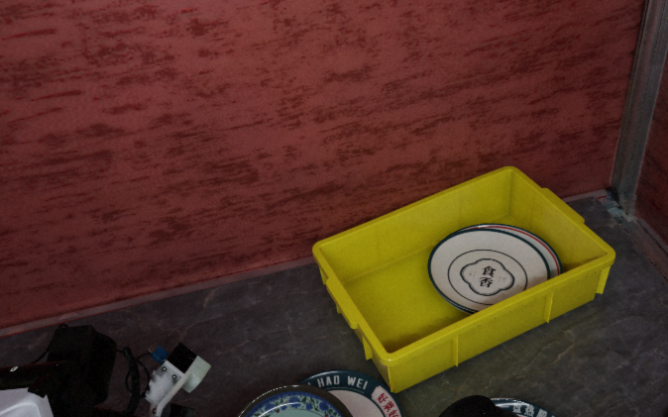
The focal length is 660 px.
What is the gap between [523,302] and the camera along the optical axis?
86.4 cm

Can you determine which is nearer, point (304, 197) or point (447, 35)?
point (447, 35)

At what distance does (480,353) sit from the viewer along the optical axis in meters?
0.92

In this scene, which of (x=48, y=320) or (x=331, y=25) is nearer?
(x=331, y=25)

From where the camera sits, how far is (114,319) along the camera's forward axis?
3.445ft

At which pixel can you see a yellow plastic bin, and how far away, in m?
(356, 279), 1.045 m

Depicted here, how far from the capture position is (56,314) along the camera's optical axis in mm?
1102

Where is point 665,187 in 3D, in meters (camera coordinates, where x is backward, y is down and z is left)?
(-1.065, -0.034, -0.534)

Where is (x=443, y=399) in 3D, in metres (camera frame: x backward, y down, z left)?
(-0.875, 0.253, -0.145)

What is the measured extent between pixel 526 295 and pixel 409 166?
0.29 metres

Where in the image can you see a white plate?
(557, 264)

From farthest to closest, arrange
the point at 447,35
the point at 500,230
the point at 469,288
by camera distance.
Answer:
the point at 500,230 > the point at 469,288 > the point at 447,35

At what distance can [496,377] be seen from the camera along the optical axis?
2.920 feet

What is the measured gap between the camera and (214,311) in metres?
1.04

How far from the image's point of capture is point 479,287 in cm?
98.4

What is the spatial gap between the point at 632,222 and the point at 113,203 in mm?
863

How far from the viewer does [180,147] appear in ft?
3.05

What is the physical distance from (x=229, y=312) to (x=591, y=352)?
0.53 meters

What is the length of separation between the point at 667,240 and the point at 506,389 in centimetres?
43.4
